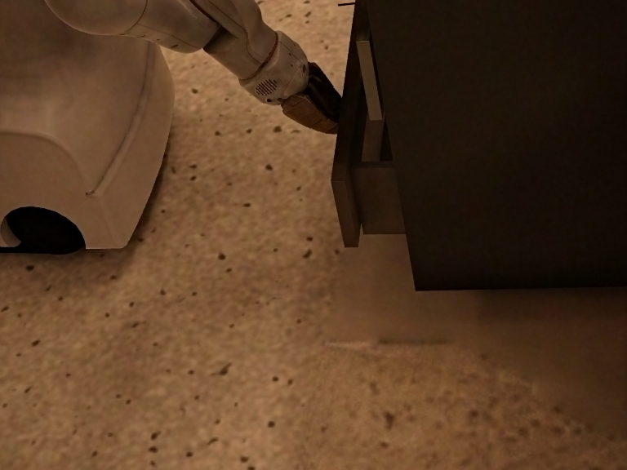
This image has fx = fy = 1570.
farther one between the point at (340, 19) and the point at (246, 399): The point at (340, 19)
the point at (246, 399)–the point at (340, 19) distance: 0.8 m
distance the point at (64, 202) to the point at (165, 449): 0.4 m
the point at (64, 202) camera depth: 2.3 m
